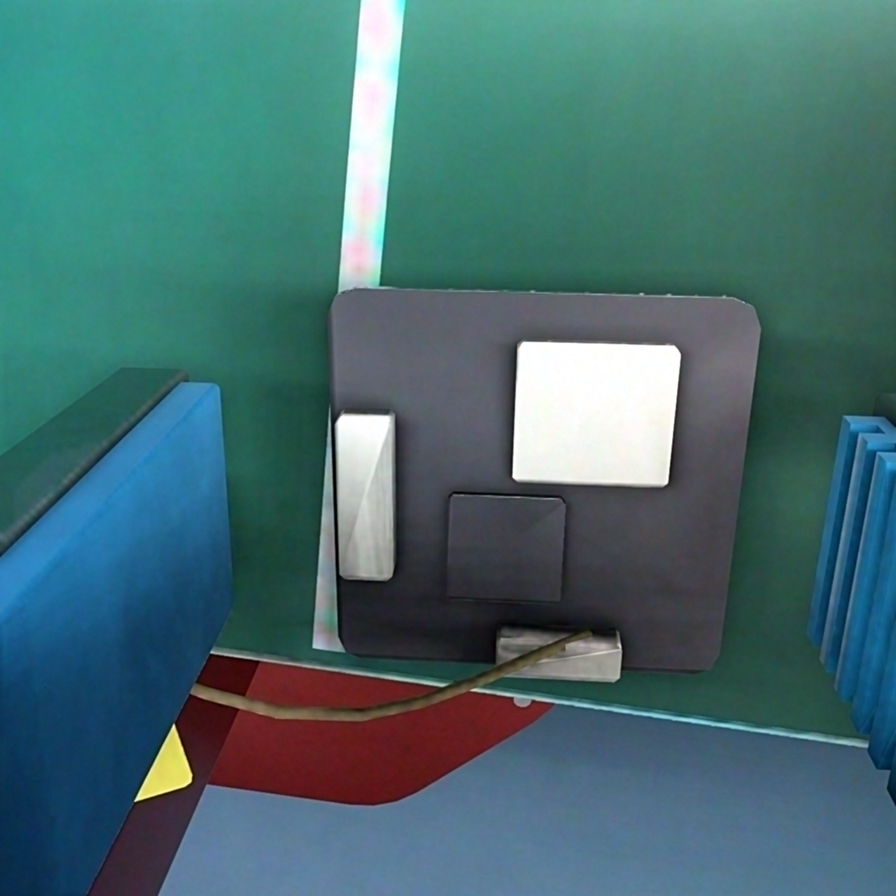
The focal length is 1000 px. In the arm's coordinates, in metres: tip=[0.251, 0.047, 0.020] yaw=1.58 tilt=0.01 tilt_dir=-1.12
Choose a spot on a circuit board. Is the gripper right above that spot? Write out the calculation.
Circuit board: at (463, 445)
Where the gripper would land: (521, 482)
Gap right in the picture ≈ -0.006 m
Gap up in the picture ≈ 0.003 m
Picture right, in the arm's axes = (cos(yaw), sin(yaw)) = (cos(1.58), sin(1.58)) = (-0.009, 1.000)
Picture up, in the arm's axes = (-sin(yaw), cos(yaw)) = (-1.000, -0.009)
Move = gap right × picture right + gap up × picture up = -0.006 × (-0.009, 1.000) + 0.003 × (-1.000, -0.009) = (-0.003, -0.006) m
New position = tip + move = (0.251, 0.047) + (-0.003, -0.006) = (0.248, 0.041) m
Distance to move = √((-0.003)² + (-0.006)²) = 0.007 m
Lined up (within 0.02 m)? 0.007 < 0.02, so yes
